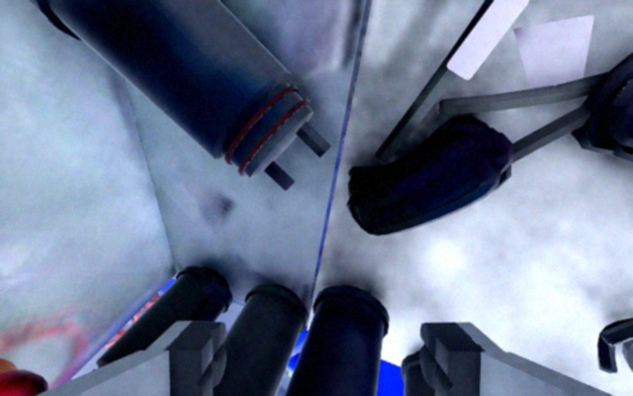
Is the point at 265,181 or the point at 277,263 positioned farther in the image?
the point at 277,263

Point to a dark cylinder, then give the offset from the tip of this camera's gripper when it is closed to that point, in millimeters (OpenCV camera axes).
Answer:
(239, 79), offset (-24, -81, -11)

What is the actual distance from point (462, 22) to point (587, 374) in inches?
7.27

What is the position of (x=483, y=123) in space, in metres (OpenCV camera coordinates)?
(0.056, -0.025, 0.086)

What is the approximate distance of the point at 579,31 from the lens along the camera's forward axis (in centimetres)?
7.1

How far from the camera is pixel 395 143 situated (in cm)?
8.0

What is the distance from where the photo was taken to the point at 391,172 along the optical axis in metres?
0.095

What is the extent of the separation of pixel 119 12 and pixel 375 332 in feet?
0.522

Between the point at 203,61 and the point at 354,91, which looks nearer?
the point at 203,61

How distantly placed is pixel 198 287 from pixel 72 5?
154 millimetres

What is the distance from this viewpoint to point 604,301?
11.1 centimetres

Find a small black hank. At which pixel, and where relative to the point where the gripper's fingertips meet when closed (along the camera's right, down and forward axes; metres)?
[437, 178], offset (0.036, -0.053, -0.003)

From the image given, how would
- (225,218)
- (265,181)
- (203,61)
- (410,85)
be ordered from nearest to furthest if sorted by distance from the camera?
(203,61) → (410,85) → (265,181) → (225,218)

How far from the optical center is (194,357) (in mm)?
66

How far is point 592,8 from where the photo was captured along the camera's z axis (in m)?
0.069

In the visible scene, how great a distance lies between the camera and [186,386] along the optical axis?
6.6cm

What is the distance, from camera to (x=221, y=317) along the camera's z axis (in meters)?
1.091

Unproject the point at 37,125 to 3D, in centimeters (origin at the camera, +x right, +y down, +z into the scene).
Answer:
(-10.9, -2.8, 10.0)

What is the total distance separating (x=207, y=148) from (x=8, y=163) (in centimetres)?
7.9
